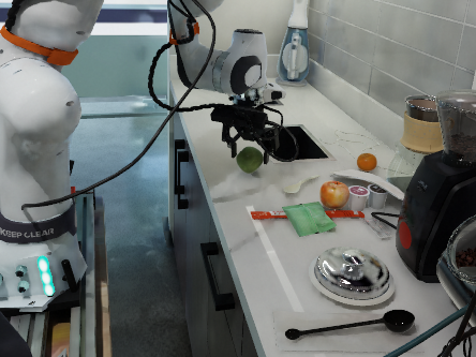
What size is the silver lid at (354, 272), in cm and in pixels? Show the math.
Actual size ~ 13.0 cm
Opposite edges: (315, 272), (388, 272)
Size in pixels = 388 - 315 = 73 px
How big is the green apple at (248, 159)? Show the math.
Actual size ~ 6.8 cm
Opposite edges: (240, 168), (258, 150)
Size in pixels = sqrt((258 - 240)**2 + (168 - 150)**2) = 25 px
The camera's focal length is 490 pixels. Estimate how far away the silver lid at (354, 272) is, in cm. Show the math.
Distance from the camera = focal length * actual size / size in pixels = 490 * 13.0 / 73 = 87.3 cm
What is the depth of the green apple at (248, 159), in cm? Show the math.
Distance from the camera = focal length * actual size / size in pixels = 490 * 6.8 / 25 = 133.3 cm
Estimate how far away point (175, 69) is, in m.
2.085
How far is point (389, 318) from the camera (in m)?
0.797
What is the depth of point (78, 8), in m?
0.706
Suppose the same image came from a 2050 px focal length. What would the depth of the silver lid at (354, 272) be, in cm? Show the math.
Distance from the camera = focal length * actual size / size in pixels = 2050 * 13.0 / 73 = 365.1 cm
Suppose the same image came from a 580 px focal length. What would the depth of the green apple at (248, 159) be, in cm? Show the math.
Distance from the camera = focal length * actual size / size in pixels = 580 * 6.8 / 25 = 157.8 cm
